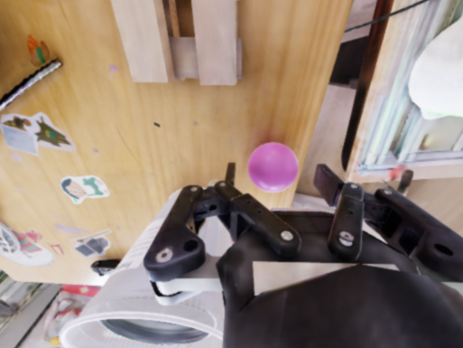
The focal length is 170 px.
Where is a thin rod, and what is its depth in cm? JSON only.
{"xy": [13, 91], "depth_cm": 15.2}
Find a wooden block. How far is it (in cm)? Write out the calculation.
Location: (210, 26)
Endpoints: (195, 39), (235, 38)
Size in pixels = sqrt((235 - 195)^2 + (39 - 38)^2) = 40 px
Physical size ≈ 2.4 cm
Distance = focal length * physical size / size in pixels = 170 * 2.4 / 40 = 10.2 cm
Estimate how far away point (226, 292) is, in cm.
6.1
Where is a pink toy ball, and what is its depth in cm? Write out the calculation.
Location: (263, 169)
Endpoints: (247, 167), (298, 167)
Size in pixels = 298 - 247 = 51 px
Physical size ≈ 4.7 cm
Distance = focal length * physical size / size in pixels = 170 * 4.7 / 51 = 15.7 cm
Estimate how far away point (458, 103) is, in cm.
28.5
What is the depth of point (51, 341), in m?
0.960
